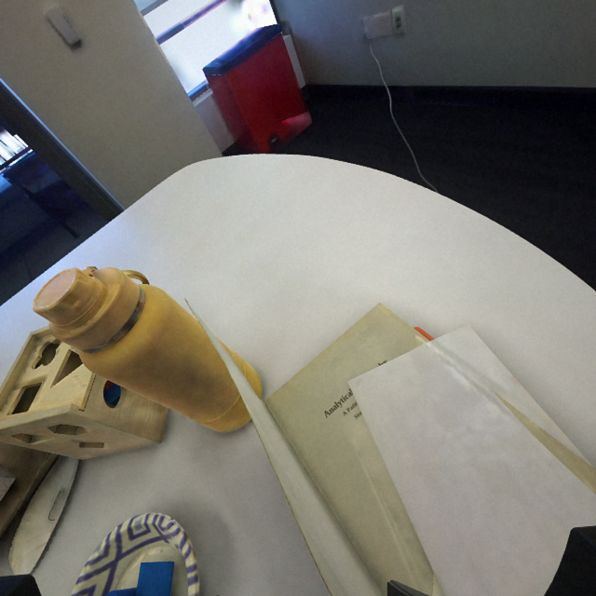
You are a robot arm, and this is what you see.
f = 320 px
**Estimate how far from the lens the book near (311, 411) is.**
33.6 cm.

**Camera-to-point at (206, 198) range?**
78.4 cm.

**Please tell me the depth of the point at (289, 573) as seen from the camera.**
29.6 cm.

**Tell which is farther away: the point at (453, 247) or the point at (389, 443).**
The point at (453, 247).

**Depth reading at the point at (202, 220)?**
73.0 cm.

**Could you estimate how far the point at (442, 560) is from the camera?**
23.3 cm.

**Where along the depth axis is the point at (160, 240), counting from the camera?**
74.4 cm.

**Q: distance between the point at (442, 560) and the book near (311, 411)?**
15.6 cm.

